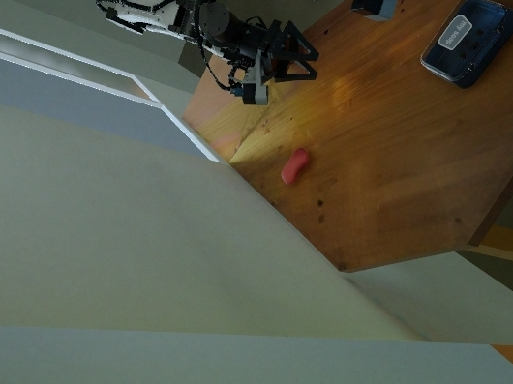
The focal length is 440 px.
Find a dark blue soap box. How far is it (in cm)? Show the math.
Location: (471, 44)
Edges: (445, 21), (495, 56)
Size in the image = sqrt((495 - 445)^2 + (56 - 21)^2) = 61 px
True size: about 9.4 cm
Distance from the camera = focal length * true size / size in the image = 440 * 9.4 / 61 = 67.8 cm
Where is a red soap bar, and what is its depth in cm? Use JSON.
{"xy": [290, 174], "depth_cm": 100.0}
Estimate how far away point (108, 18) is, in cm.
97.5
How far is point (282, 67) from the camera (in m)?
0.857
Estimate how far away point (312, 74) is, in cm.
83.8
